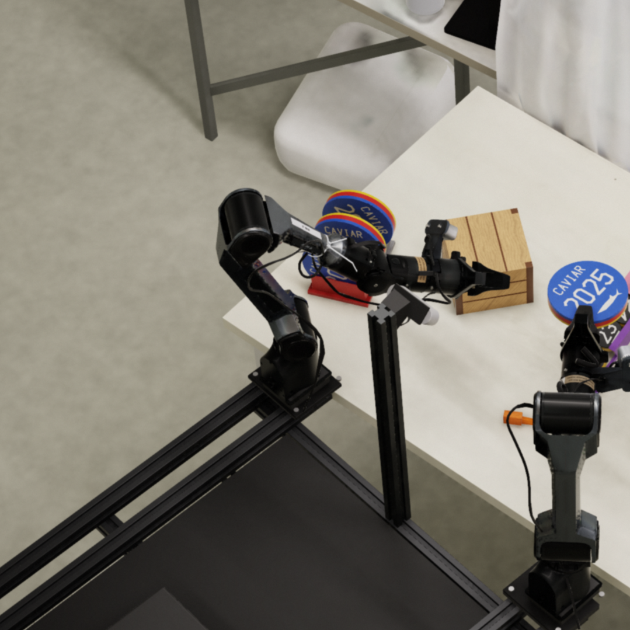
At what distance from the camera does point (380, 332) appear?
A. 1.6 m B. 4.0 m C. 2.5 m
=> B
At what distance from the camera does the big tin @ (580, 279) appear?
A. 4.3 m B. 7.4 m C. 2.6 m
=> A
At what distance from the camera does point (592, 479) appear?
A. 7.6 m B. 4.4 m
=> B
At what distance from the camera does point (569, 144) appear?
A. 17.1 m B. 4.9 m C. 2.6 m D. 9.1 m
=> B
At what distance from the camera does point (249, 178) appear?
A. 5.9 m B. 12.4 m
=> A
